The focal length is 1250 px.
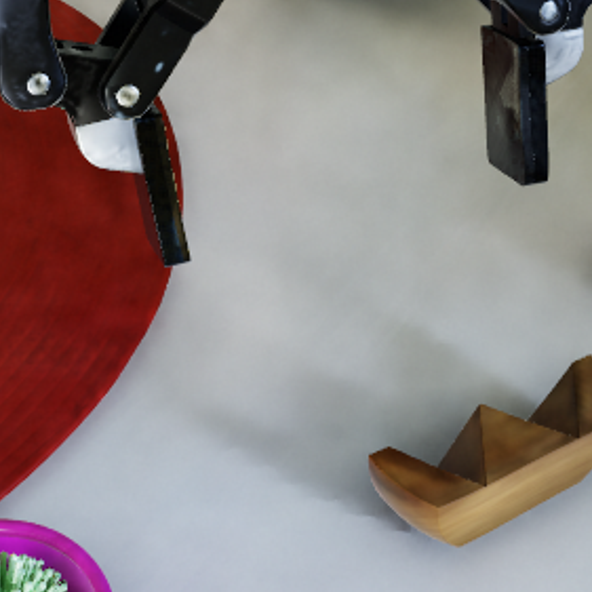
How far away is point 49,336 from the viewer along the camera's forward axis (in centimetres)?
37.3

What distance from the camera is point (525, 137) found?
0.984 feet

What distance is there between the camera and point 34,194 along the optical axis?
41.9 centimetres

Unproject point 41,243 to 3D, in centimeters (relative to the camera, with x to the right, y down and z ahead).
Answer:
(-8.2, -1.7, 40.2)

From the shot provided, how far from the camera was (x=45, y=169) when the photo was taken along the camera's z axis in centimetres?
42.9

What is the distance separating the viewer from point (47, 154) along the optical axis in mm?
435

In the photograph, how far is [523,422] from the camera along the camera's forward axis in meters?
0.325

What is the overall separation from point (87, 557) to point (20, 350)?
102mm

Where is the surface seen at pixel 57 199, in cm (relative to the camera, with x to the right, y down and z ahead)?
(-8.0, -3.3, 41.8)

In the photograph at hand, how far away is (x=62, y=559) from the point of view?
28.9 cm

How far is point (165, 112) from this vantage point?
1.488ft

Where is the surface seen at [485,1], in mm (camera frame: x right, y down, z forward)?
(47, -73, 304)

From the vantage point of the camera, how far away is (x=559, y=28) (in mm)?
288
